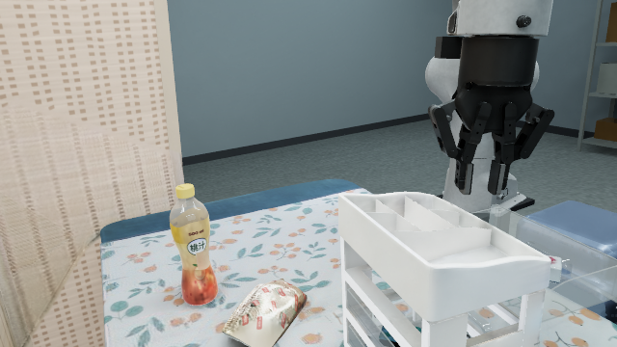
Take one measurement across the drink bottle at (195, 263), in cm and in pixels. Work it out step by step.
Real size ≈ 19.7 cm
Edges: (186, 198), (201, 305)
Size in the image = √((201 − 186)² + (305 − 198)²) = 108 px
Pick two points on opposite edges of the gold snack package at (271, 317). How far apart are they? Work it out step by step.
Real size ≈ 9.2 cm
Edges: (244, 298), (287, 329)
Size in the image = √((287 − 244)² + (329 − 298)²) = 53 px
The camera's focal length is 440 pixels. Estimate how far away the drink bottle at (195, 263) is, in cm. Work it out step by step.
Distance = focal length × real size ÷ size in the image = 440 × 19.7 ÷ 108 = 80.3 cm
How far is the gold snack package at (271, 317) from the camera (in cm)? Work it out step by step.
Distance = focal length × real size ÷ size in the image = 440 × 9.2 ÷ 53 = 76.4 cm
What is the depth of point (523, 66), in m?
0.435
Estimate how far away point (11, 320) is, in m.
1.121
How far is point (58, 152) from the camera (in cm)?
109.3
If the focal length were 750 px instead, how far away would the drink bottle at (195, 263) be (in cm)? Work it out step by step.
Distance = focal length × real size ÷ size in the image = 750 × 19.7 ÷ 108 = 136.8 cm
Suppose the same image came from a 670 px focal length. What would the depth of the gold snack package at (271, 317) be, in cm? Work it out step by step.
Distance = focal length × real size ÷ size in the image = 670 × 9.2 ÷ 53 = 116.3 cm
